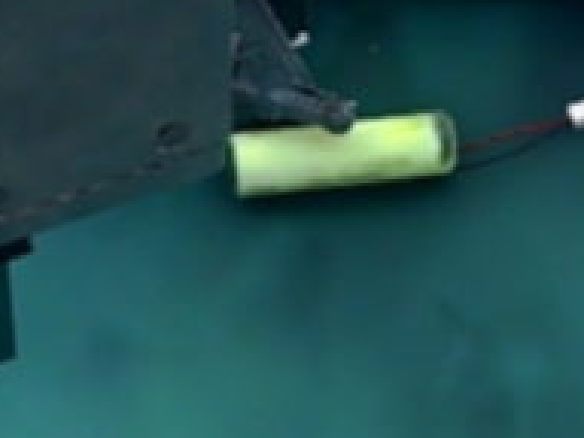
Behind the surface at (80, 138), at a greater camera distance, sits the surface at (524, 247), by 23.4 cm.
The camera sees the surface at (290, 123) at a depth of 52.3 cm.
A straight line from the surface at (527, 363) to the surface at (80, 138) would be 23.3 cm long.
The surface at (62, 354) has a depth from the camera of 47.9 cm.
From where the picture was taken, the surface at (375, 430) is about 47.5 cm away.
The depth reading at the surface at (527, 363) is 48.9 cm.
